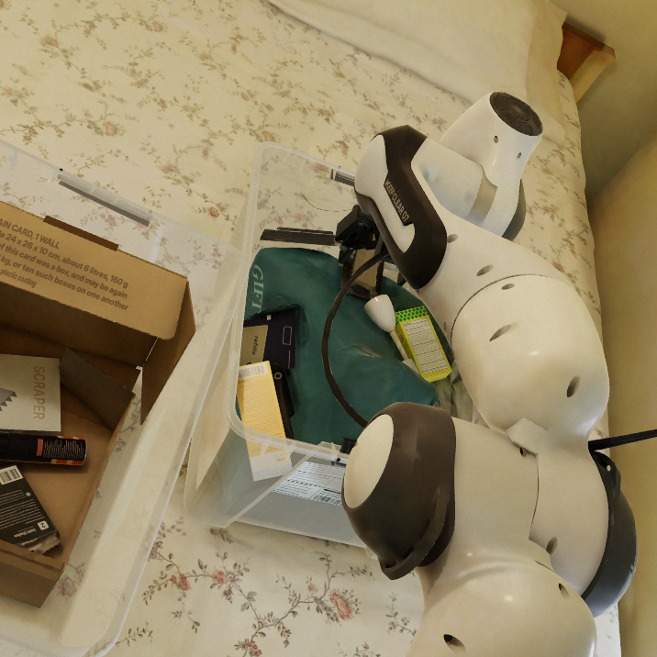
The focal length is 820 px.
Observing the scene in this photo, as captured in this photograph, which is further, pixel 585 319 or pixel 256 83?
pixel 256 83

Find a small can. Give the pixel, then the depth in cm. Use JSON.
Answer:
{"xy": [22, 449], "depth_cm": 97.4}

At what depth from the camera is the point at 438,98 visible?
2003 mm

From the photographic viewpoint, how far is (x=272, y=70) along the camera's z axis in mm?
1773

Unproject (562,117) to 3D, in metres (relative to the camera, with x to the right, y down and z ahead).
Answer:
(0.617, -0.555, 2.148)

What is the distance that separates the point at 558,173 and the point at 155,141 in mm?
1060

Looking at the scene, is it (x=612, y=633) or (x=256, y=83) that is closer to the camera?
(x=612, y=633)

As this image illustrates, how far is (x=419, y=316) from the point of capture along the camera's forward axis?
112.0 cm

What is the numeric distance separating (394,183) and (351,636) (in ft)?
1.98

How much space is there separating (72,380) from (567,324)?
0.70 meters

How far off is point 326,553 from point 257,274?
401 millimetres

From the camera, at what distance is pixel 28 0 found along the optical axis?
1.55 m

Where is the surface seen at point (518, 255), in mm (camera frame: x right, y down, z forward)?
(152, -58, 653)

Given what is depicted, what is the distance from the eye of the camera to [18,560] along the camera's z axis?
0.84m

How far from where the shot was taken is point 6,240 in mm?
909

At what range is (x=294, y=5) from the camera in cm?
191.8

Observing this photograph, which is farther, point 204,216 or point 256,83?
point 256,83

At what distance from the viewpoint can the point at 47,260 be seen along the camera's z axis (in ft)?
3.02
